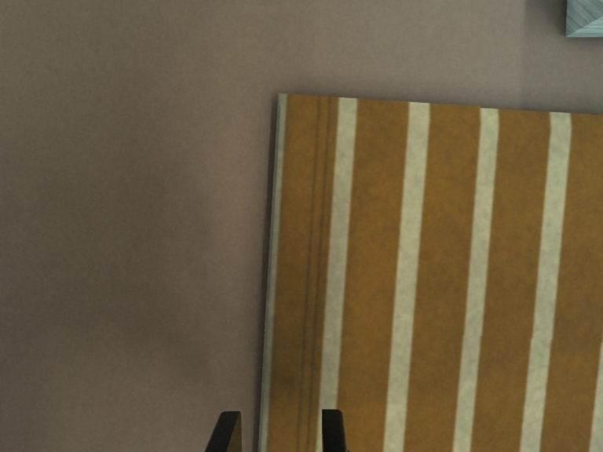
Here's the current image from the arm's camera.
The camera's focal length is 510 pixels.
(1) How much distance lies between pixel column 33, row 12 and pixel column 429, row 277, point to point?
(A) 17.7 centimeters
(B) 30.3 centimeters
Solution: (A) 17.7 centimeters
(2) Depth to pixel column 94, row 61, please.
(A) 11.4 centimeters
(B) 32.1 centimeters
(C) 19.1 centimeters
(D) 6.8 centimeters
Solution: (C) 19.1 centimeters
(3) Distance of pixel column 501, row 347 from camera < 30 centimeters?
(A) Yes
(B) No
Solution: (A) Yes
